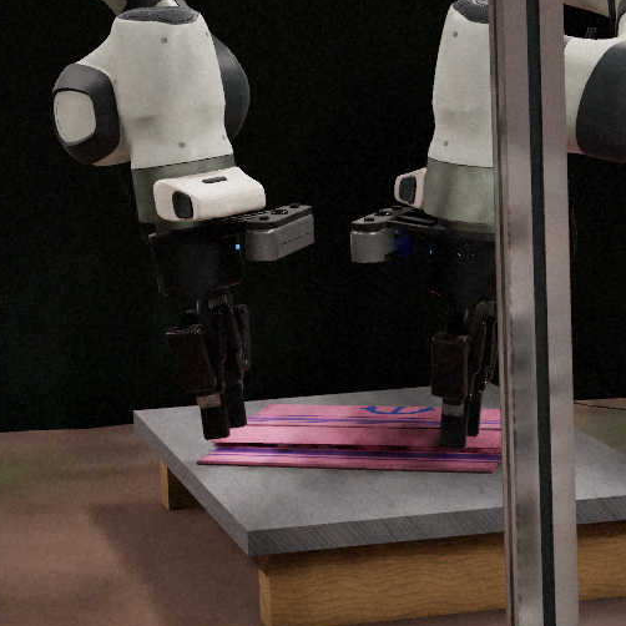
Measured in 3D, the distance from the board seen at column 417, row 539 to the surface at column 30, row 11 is 1.01 m.
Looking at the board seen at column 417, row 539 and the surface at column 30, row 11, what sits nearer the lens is the board seen at column 417, row 539.
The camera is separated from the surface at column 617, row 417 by 2.71 m.
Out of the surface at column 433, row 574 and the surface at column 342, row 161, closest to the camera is the surface at column 433, row 574.
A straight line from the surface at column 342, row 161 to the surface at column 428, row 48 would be 0.16 m long.
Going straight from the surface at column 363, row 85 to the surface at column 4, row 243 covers 0.44 m.
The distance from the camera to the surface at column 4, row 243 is 2.73 m.
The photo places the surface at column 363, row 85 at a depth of 2.76 m.
